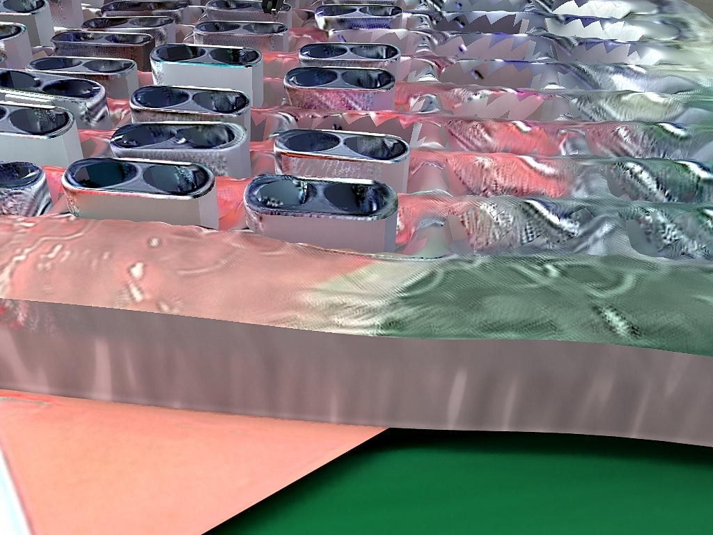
- Depth estimate for the spot at pixel 290,208, please.
(A) 12.3cm (B) 6.2cm (C) 3.1cm (D) 24.6cm
- D
- Depth estimate for the spot at pixel 448,150, please.
(A) 31.0cm (B) 14.8cm
- A
- Depth estimate for the spot at pixel 79,240, please.
(A) 39.1cm (B) 62.7cm (C) 15.2cm (D) 24.4cm
- D
- Depth estimate for the spot at pixel 249,322, please.
(A) 60.1cm (B) 36.6cm (C) 22.3cm
- C
